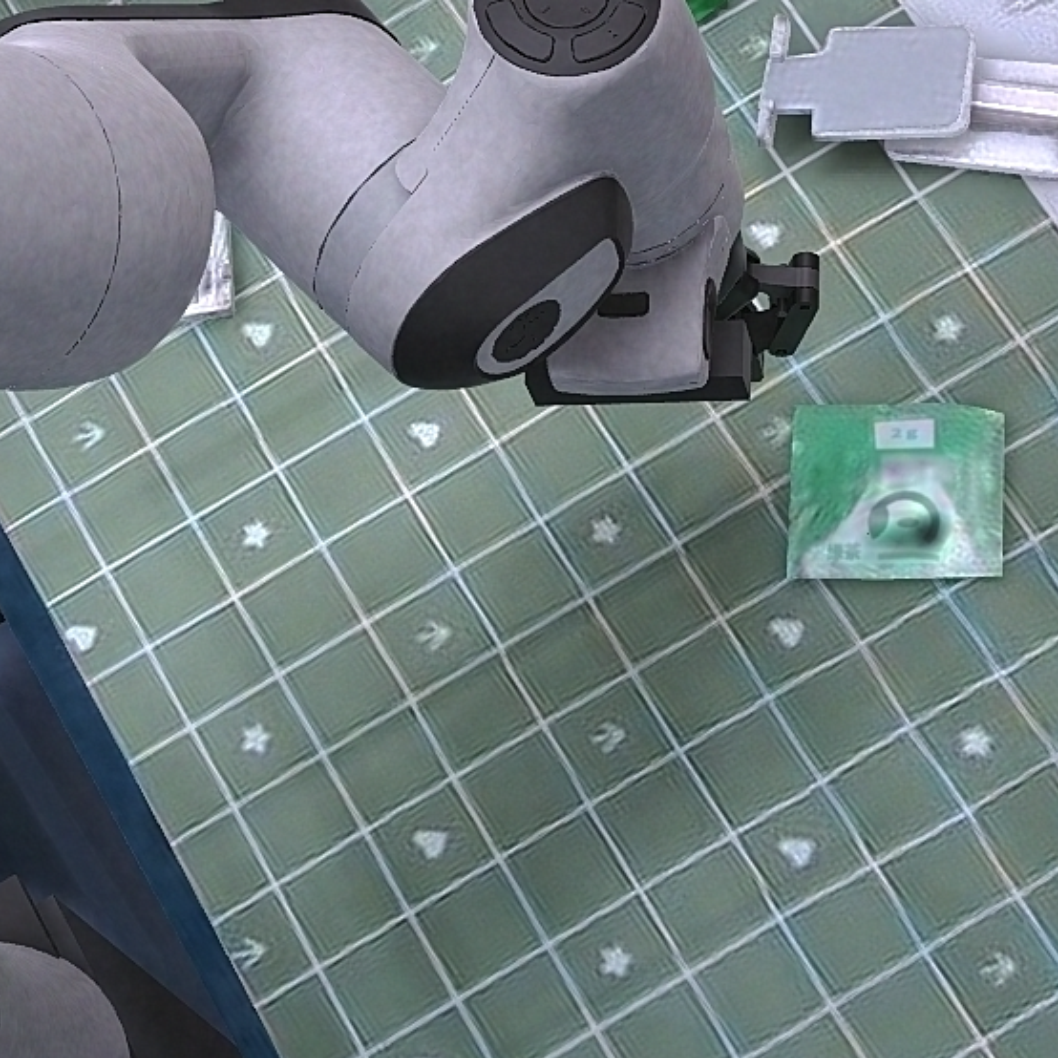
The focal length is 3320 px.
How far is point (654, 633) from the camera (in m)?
1.586
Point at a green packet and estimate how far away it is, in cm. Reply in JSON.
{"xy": [906, 478], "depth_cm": 158.7}
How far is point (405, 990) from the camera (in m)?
1.542
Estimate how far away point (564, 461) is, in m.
1.625
